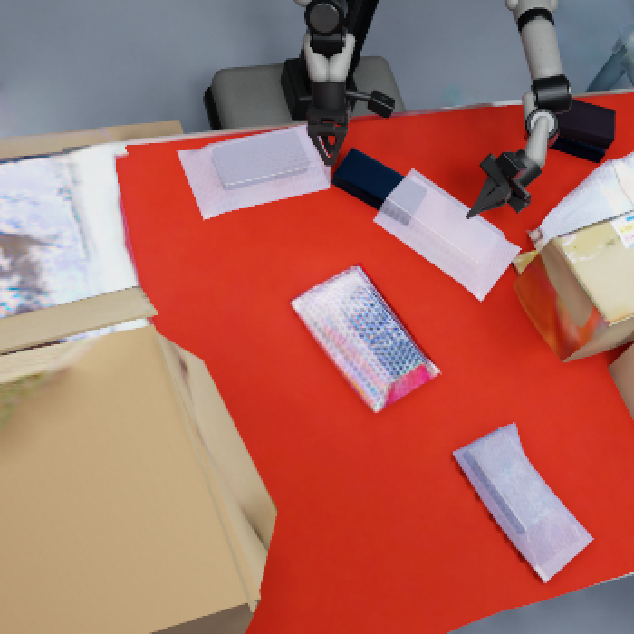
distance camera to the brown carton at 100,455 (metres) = 1.3
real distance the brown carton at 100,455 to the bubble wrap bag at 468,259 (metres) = 0.8
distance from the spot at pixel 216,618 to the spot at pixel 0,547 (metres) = 0.3
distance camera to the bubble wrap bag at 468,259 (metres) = 1.8
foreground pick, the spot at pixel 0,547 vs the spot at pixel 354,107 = spot at pixel 0,547
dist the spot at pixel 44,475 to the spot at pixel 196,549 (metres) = 0.2
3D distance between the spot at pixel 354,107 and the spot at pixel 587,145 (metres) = 0.8
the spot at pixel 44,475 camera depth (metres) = 1.3
